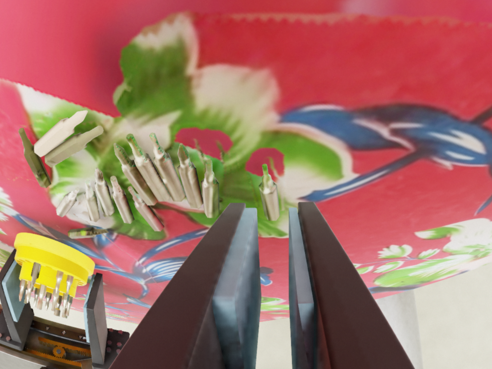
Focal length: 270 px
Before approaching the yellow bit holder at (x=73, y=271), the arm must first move 111 mm to the left and 33 mm down.
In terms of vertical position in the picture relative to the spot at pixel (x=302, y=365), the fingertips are further up.
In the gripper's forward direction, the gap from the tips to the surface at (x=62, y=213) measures 7 mm.
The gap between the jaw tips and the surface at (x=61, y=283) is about 126 mm.
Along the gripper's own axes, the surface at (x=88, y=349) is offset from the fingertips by 146 mm to the left, 114 mm down and 45 mm forward.
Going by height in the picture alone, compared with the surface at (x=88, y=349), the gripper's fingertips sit higher.
